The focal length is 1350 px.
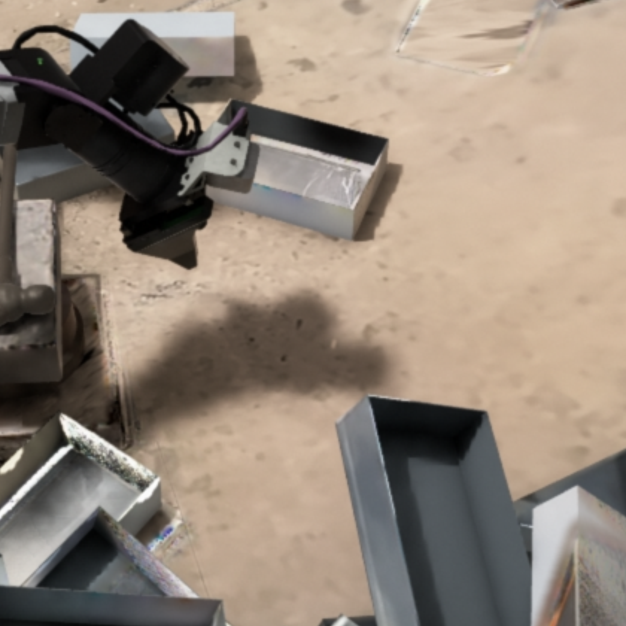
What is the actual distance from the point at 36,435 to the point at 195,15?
66.5 cm

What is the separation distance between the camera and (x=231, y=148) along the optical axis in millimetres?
1182

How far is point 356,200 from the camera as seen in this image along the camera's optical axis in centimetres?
158.1

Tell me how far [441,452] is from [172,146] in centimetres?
36.1

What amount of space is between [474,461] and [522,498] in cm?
10.0

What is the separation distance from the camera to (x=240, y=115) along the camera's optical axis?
1142mm

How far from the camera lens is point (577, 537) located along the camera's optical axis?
1.10 meters

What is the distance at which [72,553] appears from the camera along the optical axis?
120.9cm

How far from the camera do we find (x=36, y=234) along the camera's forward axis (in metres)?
1.36

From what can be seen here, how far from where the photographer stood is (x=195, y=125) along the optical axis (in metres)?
1.22

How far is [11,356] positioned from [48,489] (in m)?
0.14

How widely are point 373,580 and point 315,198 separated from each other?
0.61 meters

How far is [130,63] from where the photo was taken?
1139 mm

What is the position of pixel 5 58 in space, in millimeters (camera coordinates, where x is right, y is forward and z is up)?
(-257, 1102, 212)

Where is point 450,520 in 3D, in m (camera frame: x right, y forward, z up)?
(0.116, 1.170, -0.176)

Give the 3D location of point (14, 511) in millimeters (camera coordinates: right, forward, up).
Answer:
(-288, 1295, -192)

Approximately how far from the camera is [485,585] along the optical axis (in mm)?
1153
